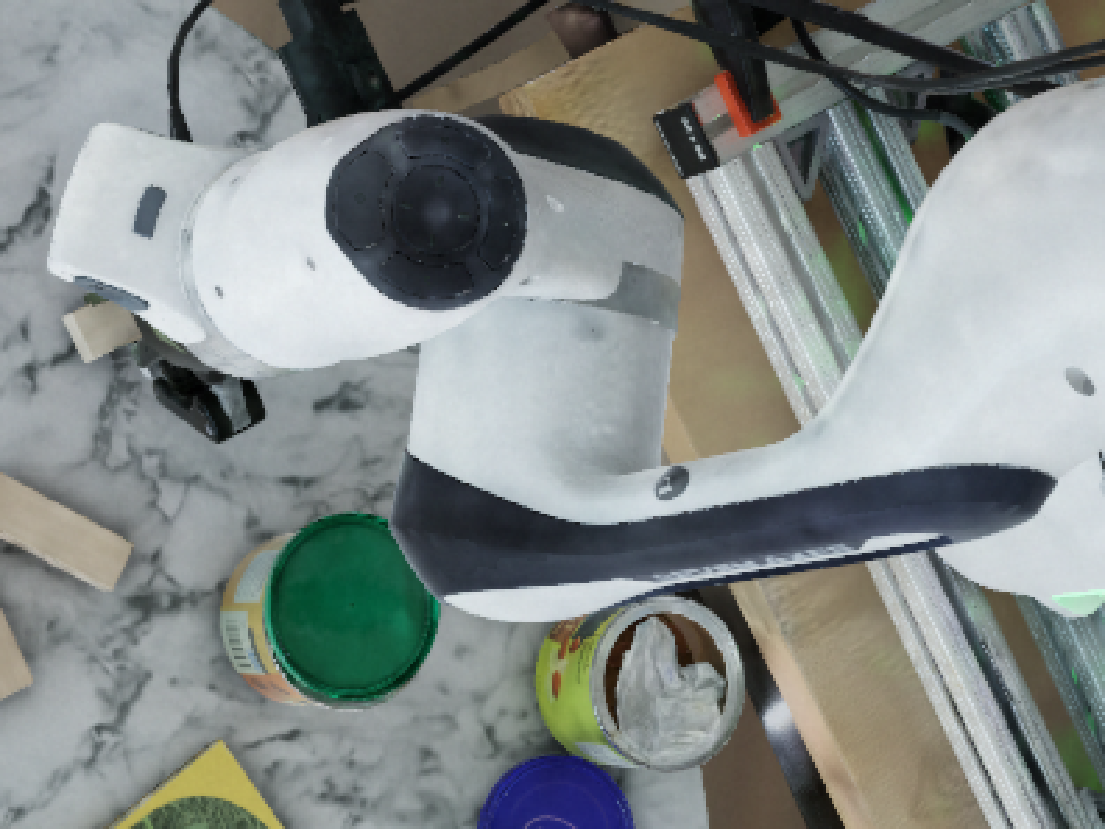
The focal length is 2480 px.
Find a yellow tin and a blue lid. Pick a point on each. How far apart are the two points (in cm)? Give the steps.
Yellow tin: at (701, 713), depth: about 122.2 cm
Blue lid: at (553, 816), depth: about 124.2 cm
Difference in the image plane: about 8.9 cm
Depth difference = 124.2 - 122.2 = 2.0 cm
Total distance = sqrt(difference in the image plane^2 + depth difference^2) = sqrt(8.9^2 + 2.0^2) = 9.1 cm
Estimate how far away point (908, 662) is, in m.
1.360
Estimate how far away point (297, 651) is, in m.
1.138
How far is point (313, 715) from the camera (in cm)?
120.9
